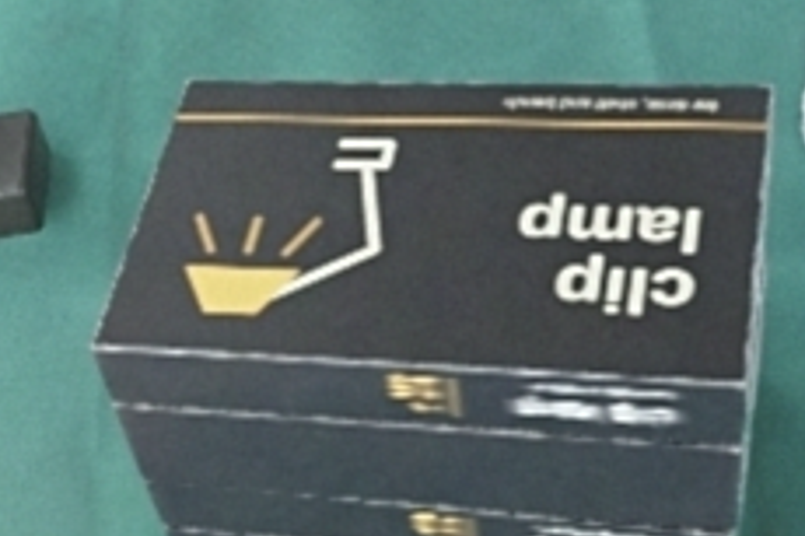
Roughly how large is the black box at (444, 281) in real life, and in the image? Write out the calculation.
Actual span ~ 14.1 cm
Opposite edges: (126, 255), (755, 308)
Apparent span = sqrt((755 - 126)**2 + (308 - 255)**2) = 631 px
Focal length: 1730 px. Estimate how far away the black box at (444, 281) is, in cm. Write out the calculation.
Depth = focal length * actual span / apparent span = 1730 * 14.1 / 631 = 38.7 cm
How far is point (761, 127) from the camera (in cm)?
38.7
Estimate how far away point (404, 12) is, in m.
0.59
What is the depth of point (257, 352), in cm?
37.7
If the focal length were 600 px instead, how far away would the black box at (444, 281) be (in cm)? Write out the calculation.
Depth = focal length * actual span / apparent span = 600 * 14.1 / 631 = 13.4 cm
